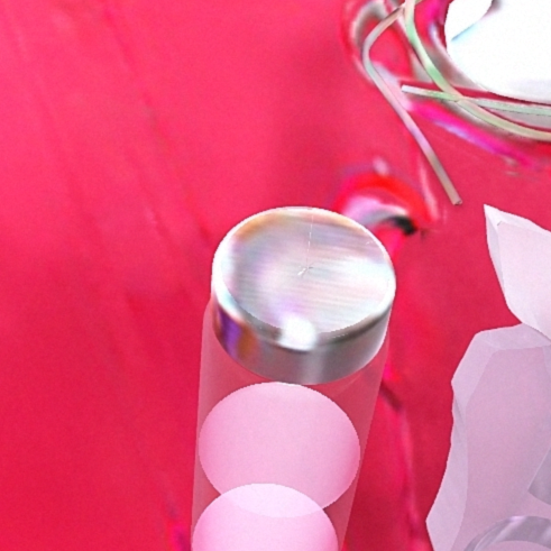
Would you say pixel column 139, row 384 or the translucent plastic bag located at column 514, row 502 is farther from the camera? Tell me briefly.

Pixel column 139, row 384, it's more distant.

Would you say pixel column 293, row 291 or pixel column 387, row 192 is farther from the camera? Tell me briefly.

Pixel column 387, row 192, it's more distant.

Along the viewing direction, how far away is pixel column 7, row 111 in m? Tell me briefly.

Depth: 0.788 m.

